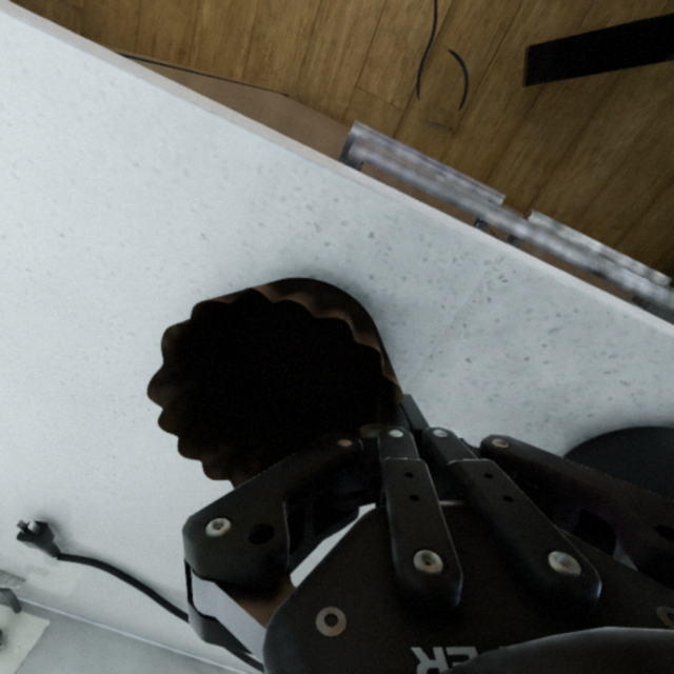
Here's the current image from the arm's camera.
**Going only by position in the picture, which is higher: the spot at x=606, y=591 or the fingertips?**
The fingertips

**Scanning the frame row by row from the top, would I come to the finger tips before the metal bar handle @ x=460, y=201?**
No

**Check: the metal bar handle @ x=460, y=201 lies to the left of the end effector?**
No

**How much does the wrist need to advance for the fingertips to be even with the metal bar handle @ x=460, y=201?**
9 cm

